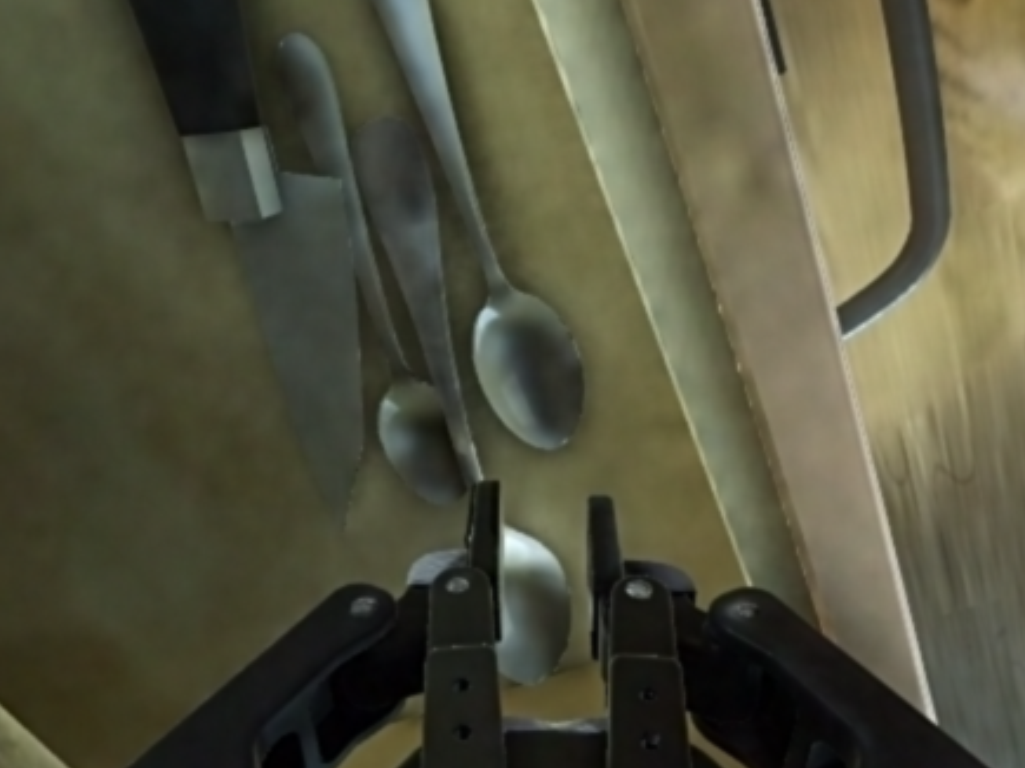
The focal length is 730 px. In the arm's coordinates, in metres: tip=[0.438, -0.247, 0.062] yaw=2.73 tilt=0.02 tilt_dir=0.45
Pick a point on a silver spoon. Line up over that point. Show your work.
Silver spoon: pixel (507, 335)
Spot straight below the gripper: (541, 420)
Gap right in the image ≈ -0.011 m
Gap up in the image ≈ 0.028 m
Image right, in the arm's axes = (cos(yaw), sin(yaw)) = (cos(2.73), sin(2.73)) = (-0.916, 0.400)
Image up, in the arm's axes = (-sin(yaw), cos(yaw)) = (-0.400, -0.916)
Move = gap right × image right + gap up × image up = -0.011 × (-0.916, 0.400) + 0.028 × (-0.400, -0.916) = (-0.001, -0.030) m
New position = tip + move = (0.438, -0.247) + (-0.001, -0.030) = (0.437, -0.277) m
Distance to move = √((-0.001)² + (-0.030)²) = 0.030 m
Lined up to begin with (within 0.02 m)? 0.030 ≥ 0.02, so no
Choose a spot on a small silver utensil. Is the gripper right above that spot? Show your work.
Small silver utensil: pixel (413, 448)
Spot straight below the gripper: (541, 420)
Gap right in the image ≈ -0.043 m
Gap up in the image ≈ -0.012 m
Image right, in the arm's axes = (cos(yaw), sin(yaw)) = (cos(2.73), sin(2.73)) = (-0.916, 0.400)
Image up, in the arm's axes = (-sin(yaw), cos(yaw)) = (-0.400, -0.916)
Move = gap right × image right + gap up × image up = -0.043 × (-0.916, 0.400) + (-0.012) × (-0.400, -0.916) = (0.044, -0.006) m
New position = tip + move = (0.438, -0.247) + (0.044, -0.006) = (0.482, -0.253) m
Distance to move = √(0.044² + (-0.006)²) = 0.044 m
Lined up (within 0.02 m)? 0.044 ≥ 0.02, so no
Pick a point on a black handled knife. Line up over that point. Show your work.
Black handled knife: pixel (307, 316)
Spot straight below the gripper: (541, 420)
Gap right in the image ≈ -0.071 m
Gap up in the image ≈ 0.036 m
Image right, in the arm's axes = (cos(yaw), sin(yaw)) = (cos(2.73), sin(2.73)) = (-0.916, 0.400)
Image up, in the arm's axes = (-sin(yaw), cos(yaw)) = (-0.400, -0.916)
Move = gap right × image right + gap up × image up = -0.071 × (-0.916, 0.400) + 0.036 × (-0.400, -0.916) = (0.051, -0.061) m
New position = tip + move = (0.438, -0.247) + (0.051, -0.061) = (0.489, -0.308) m
Distance to move = √(0.051² + (-0.061)²) = 0.080 m
Lined up to begin with (within 0.02 m)? 0.080 ≥ 0.02, so no
